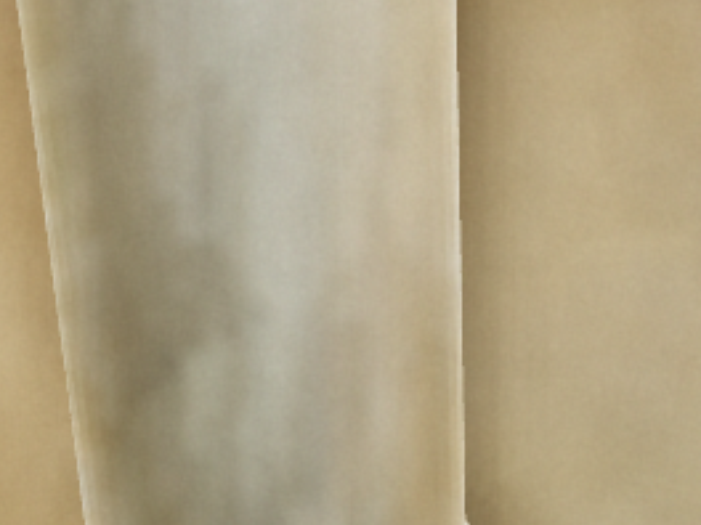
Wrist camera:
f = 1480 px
| the surface at 412,497 z distance from camera | 116 mm |
| the surface at 83,279 z distance from camera | 111 mm |
| depth at the surface at 155,478 | 112 mm |
| nearest to cam (the surface at 57,232|the surface at 614,346) | the surface at 57,232 |
| camera range to the surface at 120,33 | 101 mm |
| the surface at 33,22 camera depth | 107 mm |
